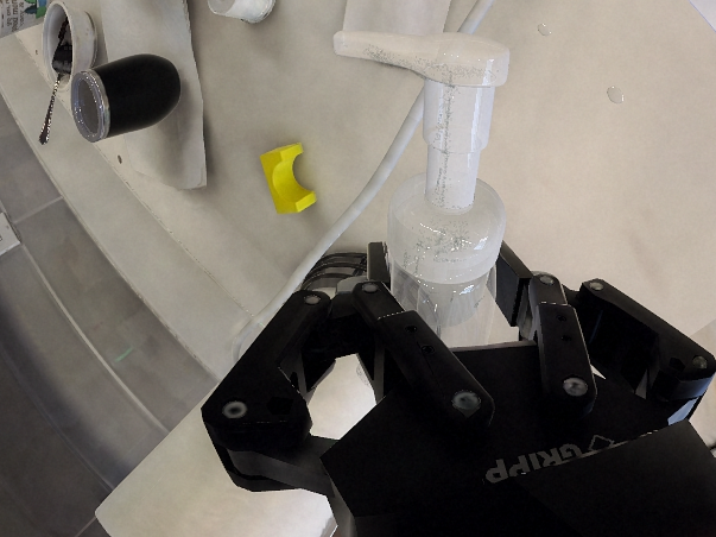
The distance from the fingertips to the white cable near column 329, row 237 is 4.3 inches.
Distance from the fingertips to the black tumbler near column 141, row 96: 13.7 inches.
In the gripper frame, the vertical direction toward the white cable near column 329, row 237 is down.
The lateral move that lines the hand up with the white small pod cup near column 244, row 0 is 5.2 inches to the left.
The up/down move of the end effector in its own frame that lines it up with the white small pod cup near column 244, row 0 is 6.3 inches up.
